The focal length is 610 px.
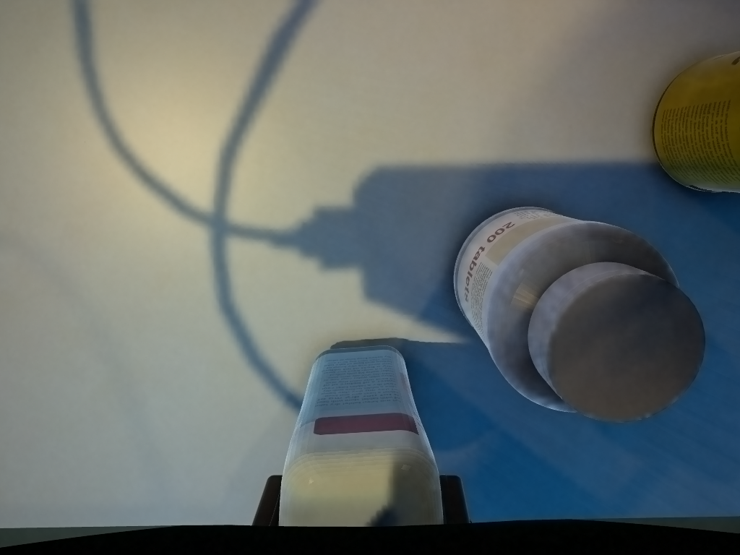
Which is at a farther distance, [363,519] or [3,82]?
[3,82]

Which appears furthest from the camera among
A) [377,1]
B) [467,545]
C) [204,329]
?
[204,329]

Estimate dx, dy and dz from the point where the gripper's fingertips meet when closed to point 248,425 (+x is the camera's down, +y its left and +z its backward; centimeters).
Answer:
(-0.7, 4.9, -6.6)

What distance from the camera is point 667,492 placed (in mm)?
266

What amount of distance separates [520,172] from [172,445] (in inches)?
7.08

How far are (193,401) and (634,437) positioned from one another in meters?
0.186

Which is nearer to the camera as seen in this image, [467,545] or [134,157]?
[467,545]

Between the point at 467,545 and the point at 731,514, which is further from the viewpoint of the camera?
the point at 731,514

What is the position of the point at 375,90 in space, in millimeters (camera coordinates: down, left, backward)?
(-70, -2, -229)

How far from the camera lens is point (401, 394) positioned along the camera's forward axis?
0.188 metres

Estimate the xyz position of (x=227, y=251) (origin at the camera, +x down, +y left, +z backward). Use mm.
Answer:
(-10, 56, -239)

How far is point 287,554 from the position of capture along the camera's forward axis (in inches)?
0.68

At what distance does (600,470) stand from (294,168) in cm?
18.1

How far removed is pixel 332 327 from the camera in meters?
0.247

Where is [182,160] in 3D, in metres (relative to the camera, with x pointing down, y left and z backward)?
(-0.044, 0.071, -0.232)

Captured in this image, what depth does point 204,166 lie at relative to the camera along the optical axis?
0.763 feet

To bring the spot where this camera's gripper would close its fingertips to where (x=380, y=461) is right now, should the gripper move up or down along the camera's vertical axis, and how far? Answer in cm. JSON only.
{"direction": "up", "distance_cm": 2.4}

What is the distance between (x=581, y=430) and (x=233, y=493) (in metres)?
0.150

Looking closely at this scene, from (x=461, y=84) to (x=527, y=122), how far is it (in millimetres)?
29

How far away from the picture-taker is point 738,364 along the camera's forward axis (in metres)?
0.255

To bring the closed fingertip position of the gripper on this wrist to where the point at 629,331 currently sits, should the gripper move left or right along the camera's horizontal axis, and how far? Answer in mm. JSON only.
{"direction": "right", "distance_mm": 65}

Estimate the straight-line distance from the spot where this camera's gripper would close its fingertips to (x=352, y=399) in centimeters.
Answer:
3.2

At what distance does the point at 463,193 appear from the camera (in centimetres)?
23.7

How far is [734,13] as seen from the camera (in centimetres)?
22.7

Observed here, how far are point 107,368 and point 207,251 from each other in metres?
0.064

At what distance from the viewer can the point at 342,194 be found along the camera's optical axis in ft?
0.775

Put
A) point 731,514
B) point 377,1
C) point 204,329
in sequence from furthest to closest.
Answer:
1. point 731,514
2. point 204,329
3. point 377,1
